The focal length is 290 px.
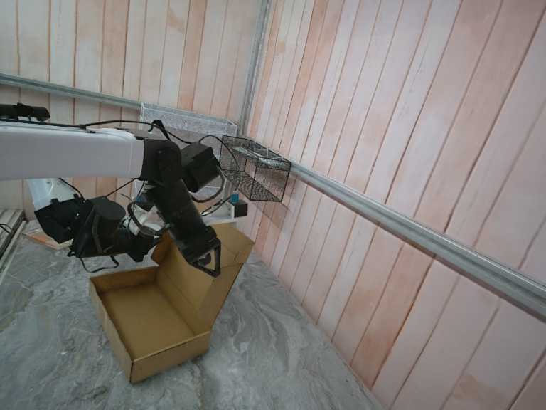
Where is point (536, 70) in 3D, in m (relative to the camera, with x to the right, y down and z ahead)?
(0.377, -0.192, 0.420)

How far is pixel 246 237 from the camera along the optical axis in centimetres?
62.4

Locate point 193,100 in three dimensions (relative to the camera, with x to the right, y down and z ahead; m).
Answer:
(-0.307, -0.403, 1.133)

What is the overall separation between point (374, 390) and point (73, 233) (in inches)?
27.86

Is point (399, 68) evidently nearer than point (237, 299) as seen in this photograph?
Yes

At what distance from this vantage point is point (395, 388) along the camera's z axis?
58.0cm

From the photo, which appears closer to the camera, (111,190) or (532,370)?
(532,370)

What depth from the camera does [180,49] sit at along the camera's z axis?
3.456ft

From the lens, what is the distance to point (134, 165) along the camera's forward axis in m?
0.38

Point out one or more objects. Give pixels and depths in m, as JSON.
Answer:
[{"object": "white wire basket rack", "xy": [184, 127], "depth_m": 1.008}, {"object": "black wire basket", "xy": [264, 166], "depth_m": 0.830}]

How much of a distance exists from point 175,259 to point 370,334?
49.7 cm

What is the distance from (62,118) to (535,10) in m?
1.21

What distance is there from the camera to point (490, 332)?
17.77 inches

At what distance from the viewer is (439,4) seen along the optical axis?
555mm

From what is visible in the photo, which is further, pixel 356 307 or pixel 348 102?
pixel 348 102

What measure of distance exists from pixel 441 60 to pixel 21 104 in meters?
0.83

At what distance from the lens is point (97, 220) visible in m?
0.55

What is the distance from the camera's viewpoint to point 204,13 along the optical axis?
1.04 m
